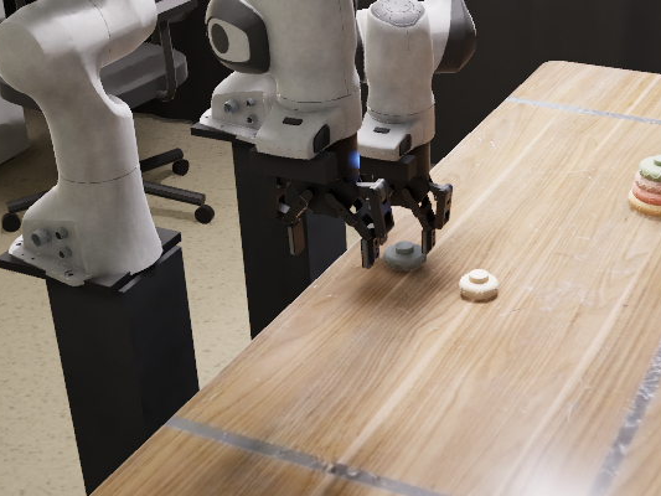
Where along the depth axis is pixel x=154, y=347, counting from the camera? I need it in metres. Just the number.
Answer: 1.8
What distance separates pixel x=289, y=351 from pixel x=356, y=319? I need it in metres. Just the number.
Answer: 0.1
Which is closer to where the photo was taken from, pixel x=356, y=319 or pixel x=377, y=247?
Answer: pixel x=377, y=247
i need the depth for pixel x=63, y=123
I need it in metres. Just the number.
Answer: 1.6
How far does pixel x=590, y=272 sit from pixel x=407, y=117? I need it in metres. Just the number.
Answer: 0.3
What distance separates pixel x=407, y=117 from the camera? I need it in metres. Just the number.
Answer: 1.6
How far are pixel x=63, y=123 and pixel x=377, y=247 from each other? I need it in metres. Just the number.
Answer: 0.5
